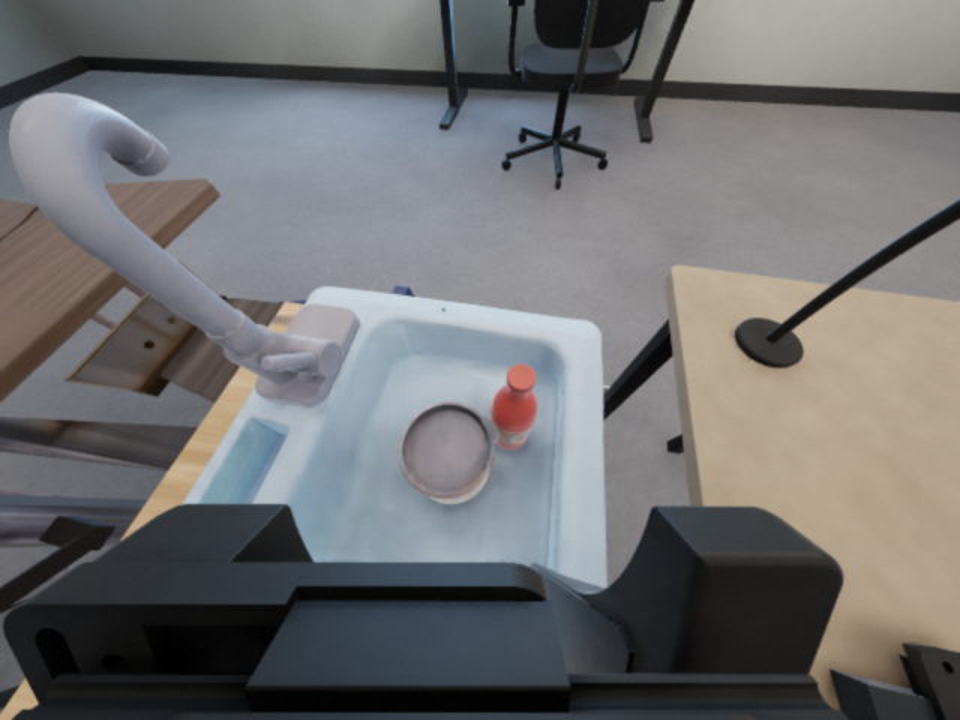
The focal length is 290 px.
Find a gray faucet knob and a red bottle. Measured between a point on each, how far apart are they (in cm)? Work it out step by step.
Gray faucet knob: pixel (269, 365), depth ≈ 14.9 cm
Red bottle: pixel (518, 416), depth ≈ 19.0 cm
Offset in the image plane ≈ 13.7 cm
Depth offset = 19.0 − 14.9 = 4.1 cm
Distance = √(offset in the image plane² + depth offset²) = √(13.7² + 4.1²) = 14.3 cm
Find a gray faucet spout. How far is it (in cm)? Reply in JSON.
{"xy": [53, 138], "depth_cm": 10.5}
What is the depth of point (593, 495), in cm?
18.4
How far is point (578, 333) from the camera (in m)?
0.25
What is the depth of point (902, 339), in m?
0.37
